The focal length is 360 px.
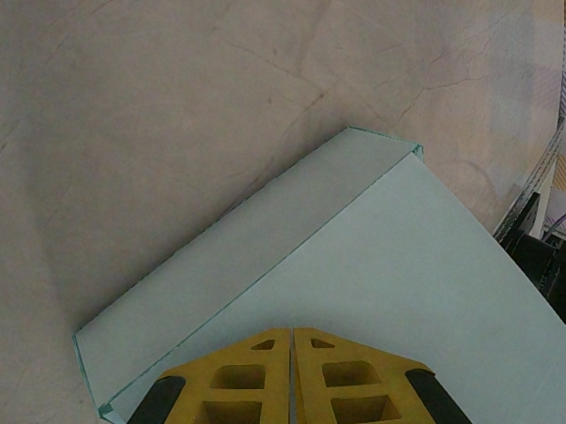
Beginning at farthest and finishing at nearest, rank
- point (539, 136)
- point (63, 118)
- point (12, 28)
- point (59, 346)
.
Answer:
point (539, 136) > point (59, 346) > point (63, 118) > point (12, 28)

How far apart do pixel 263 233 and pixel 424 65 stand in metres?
0.143

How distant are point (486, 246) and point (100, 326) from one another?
0.480ft

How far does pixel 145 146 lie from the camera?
0.114 m

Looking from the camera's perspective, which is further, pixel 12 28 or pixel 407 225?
pixel 407 225

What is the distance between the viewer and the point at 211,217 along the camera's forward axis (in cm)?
14.1

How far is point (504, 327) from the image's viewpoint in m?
0.110

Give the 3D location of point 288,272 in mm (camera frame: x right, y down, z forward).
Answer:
(2, 19, 112)

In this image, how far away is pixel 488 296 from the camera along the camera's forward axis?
11.4 centimetres

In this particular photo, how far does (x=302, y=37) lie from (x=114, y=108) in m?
0.078

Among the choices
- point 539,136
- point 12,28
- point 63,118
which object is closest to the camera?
point 12,28

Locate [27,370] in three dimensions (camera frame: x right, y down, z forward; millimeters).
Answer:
(-101, 60, 109)

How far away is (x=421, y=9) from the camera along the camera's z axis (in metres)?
0.170

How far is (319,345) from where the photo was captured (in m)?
0.080

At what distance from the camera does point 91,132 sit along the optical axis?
0.330ft

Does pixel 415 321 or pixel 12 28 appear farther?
pixel 415 321

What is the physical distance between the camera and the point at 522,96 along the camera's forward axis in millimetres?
312

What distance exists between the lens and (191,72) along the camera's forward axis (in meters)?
0.114

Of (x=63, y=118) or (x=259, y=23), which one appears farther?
(x=259, y=23)

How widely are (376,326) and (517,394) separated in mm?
63

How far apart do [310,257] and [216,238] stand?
0.038 m

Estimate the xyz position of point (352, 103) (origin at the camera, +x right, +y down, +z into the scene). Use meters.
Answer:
(0.033, -0.052, 0.165)

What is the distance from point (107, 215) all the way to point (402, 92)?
15.8cm
